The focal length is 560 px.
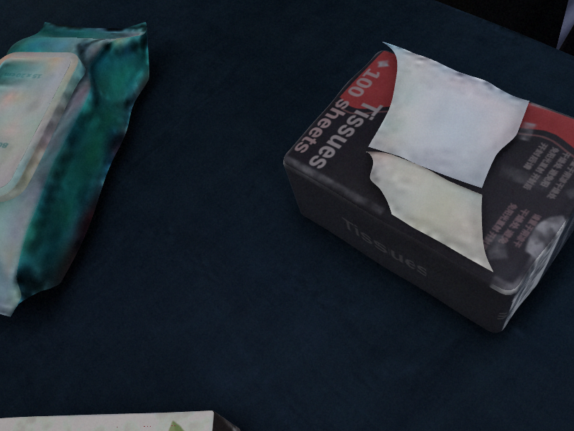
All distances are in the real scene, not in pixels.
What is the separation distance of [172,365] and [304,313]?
0.227 ft

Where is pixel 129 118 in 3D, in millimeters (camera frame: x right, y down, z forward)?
(-103, -63, 356)

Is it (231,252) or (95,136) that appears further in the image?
(95,136)

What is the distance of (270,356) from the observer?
0.872 feet

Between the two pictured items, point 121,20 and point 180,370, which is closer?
point 180,370

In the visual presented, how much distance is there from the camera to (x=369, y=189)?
238 millimetres

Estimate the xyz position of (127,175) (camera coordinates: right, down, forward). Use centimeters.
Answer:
(-9.9, -2.5, 34.1)

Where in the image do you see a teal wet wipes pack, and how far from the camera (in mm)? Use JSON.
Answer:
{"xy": [71, 124], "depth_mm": 310}

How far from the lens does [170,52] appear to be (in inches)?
15.44

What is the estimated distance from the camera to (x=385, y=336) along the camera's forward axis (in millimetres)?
260

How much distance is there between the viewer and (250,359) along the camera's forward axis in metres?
0.267

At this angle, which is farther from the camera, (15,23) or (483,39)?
(15,23)

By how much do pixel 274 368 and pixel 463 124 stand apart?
139 mm

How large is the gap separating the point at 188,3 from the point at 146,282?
0.758ft

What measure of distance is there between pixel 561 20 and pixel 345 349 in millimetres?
459

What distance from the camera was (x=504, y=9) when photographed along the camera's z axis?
1.522 ft

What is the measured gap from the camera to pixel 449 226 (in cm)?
21.6

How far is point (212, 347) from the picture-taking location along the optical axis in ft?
0.899
